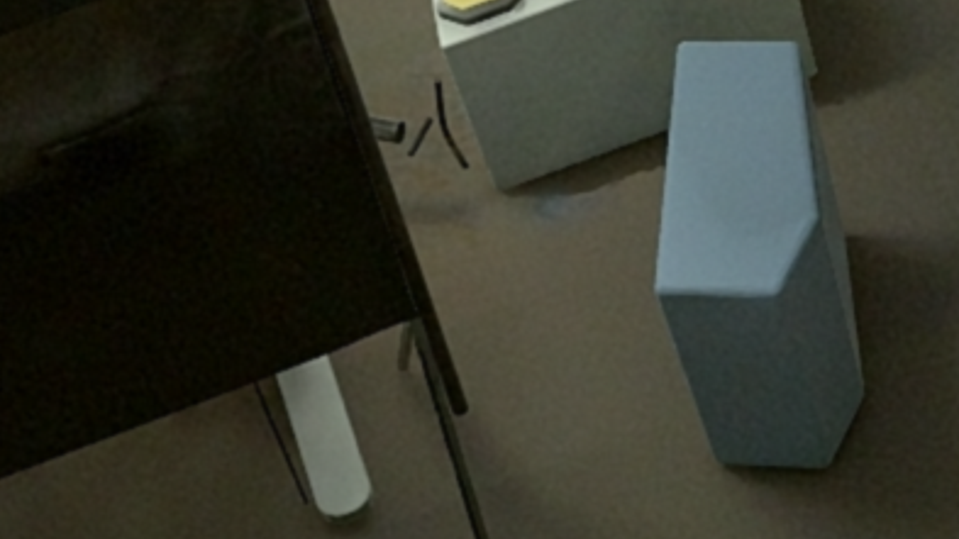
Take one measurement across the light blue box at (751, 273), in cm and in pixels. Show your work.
Real size ≈ 52.1 cm
Edges: (722, 41), (775, 465)
Apparent size = sqrt((775 - 722)^2 + (465 - 41)^2) = 427 px
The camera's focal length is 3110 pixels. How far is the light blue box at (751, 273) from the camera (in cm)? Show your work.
Depth = focal length * real size / apparent size = 3110 * 52.1 / 427 = 379.5 cm
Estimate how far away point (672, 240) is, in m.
3.574
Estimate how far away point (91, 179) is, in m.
3.303
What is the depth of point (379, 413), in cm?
402.6
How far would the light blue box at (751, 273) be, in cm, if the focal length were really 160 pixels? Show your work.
Depth = focal length * real size / apparent size = 160 * 52.1 / 427 = 19.5 cm
